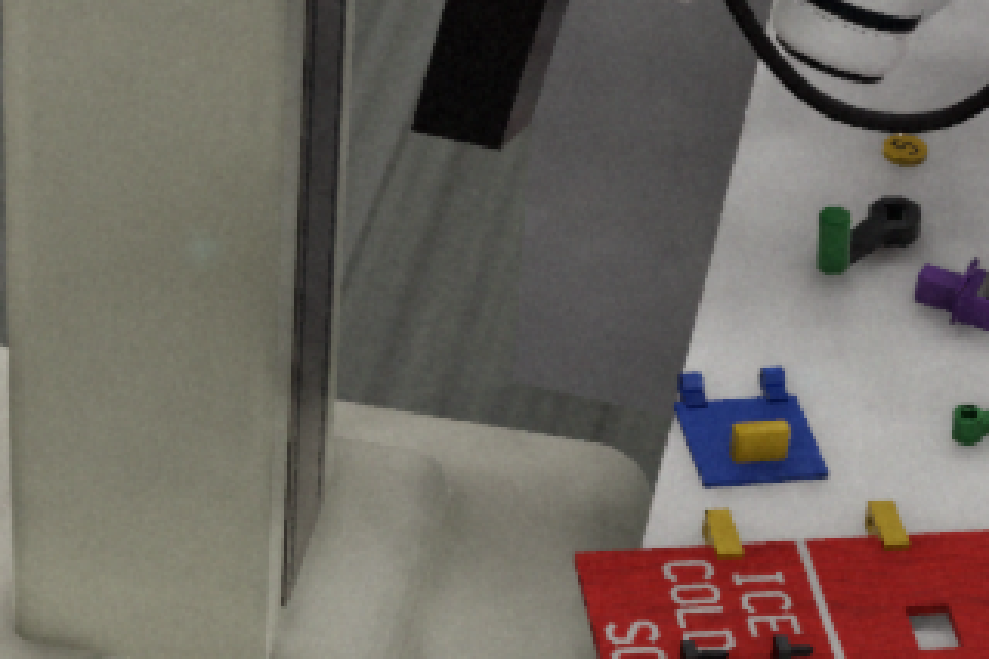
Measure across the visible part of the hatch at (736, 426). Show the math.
Actual span ≈ 5.9 cm
Opposite edges: (683, 431), (806, 421)
Span in pixels = √((806 - 683)² + (431 - 421)²) = 123 px
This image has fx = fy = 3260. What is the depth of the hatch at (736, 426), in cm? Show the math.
Depth = focal length × actual span / span in pixels = 3260 × 5.9 / 123 = 156.4 cm
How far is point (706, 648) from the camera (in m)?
1.39
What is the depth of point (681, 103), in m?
2.57
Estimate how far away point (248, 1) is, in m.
1.68
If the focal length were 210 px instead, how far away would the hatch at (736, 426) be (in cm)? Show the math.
Depth = focal length × actual span / span in pixels = 210 × 5.9 / 123 = 10.1 cm
